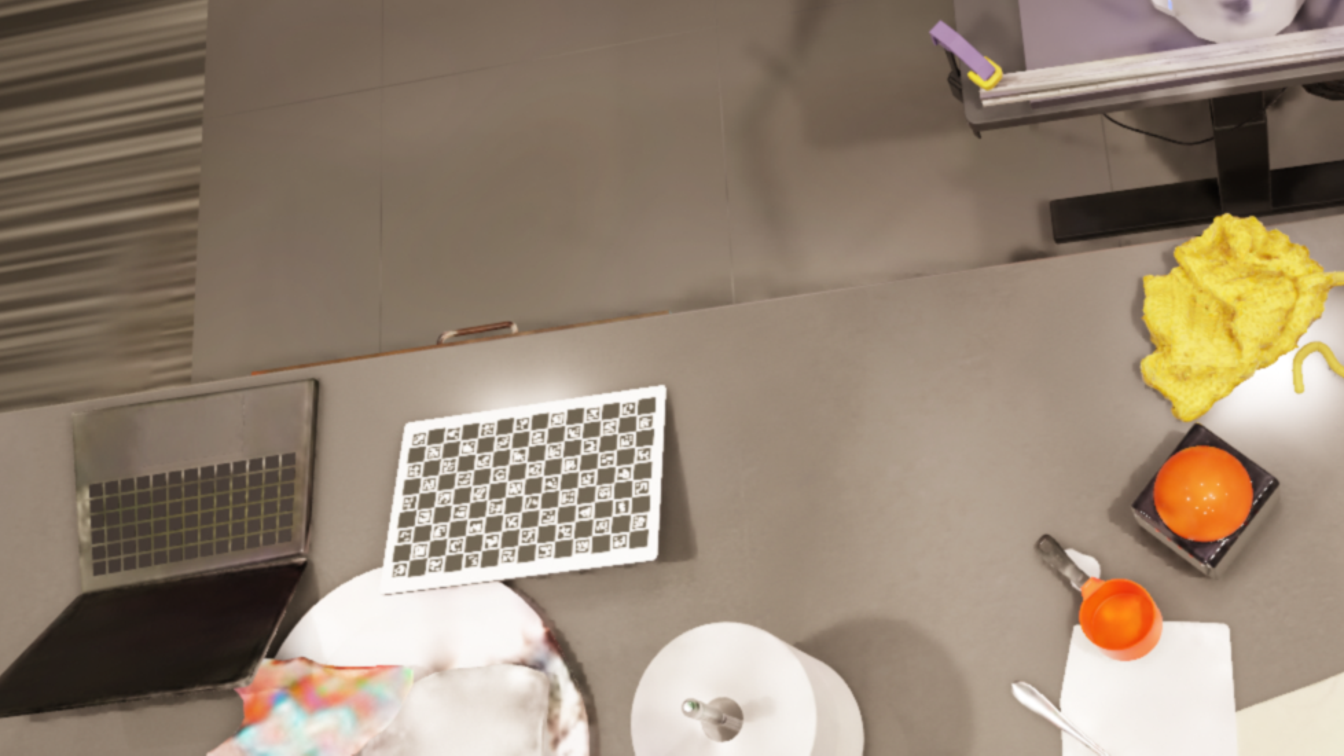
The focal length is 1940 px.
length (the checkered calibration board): 0.30 m
